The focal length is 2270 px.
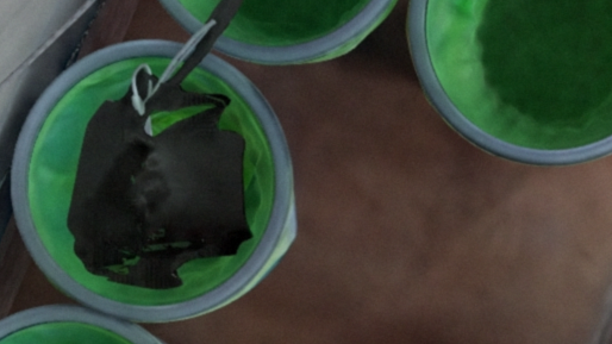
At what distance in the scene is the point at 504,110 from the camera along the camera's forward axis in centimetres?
222.2

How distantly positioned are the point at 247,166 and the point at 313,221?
131 mm

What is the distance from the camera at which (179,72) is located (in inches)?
82.78

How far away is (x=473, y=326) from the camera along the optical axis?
7.814ft

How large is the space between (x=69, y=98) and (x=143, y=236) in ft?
0.489

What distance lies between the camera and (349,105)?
7.886 ft

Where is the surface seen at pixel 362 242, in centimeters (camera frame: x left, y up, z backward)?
(-6.0, -7.4, -239.7)

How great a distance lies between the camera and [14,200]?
7.018ft

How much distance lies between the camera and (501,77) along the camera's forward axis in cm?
234.9

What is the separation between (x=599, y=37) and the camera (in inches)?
92.87

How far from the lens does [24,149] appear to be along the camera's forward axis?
2.140m

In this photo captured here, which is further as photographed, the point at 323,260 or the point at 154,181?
the point at 323,260

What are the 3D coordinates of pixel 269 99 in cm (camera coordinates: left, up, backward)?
(3.8, 7.7, -241.3)

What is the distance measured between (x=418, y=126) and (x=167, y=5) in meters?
0.378

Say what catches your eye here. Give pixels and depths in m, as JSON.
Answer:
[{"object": "black bag", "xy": [131, 185], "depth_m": 2.106}]

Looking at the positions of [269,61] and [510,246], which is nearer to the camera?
[269,61]

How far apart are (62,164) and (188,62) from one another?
0.188 m
